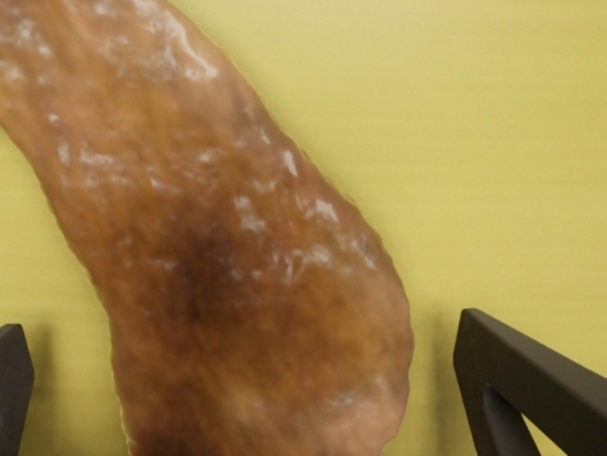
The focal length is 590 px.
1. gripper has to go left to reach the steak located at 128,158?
Yes.
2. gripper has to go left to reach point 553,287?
No.
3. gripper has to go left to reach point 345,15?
No.
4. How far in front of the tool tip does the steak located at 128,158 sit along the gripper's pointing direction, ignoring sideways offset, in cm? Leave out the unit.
1.1
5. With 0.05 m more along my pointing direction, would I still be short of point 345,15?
No.
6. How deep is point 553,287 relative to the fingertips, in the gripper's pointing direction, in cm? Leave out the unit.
1.7
